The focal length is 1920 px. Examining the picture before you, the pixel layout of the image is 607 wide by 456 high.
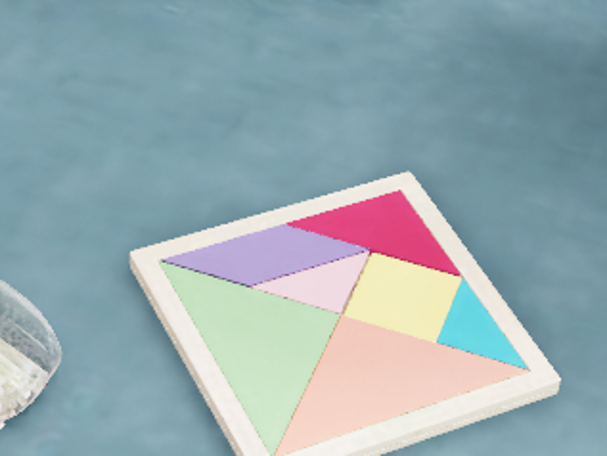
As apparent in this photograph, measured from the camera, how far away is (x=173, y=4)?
835 mm

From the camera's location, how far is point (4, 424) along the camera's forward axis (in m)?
0.665

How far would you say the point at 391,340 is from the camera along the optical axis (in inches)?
27.25

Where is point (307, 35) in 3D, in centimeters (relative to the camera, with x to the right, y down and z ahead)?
(0.2, -8.2, 82.6)

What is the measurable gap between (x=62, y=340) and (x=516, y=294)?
170 mm

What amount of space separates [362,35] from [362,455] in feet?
0.764

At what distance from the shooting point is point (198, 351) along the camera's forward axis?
2.244 ft

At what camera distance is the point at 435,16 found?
84.0 cm

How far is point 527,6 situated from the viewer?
84.8 cm

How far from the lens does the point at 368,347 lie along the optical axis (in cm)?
68.9

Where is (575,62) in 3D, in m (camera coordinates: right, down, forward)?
(0.116, -0.071, 0.823)

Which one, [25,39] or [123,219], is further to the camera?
[25,39]

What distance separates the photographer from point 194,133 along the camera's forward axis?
2.550 feet

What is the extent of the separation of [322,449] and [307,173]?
0.146m

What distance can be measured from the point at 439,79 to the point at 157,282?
0.564 feet
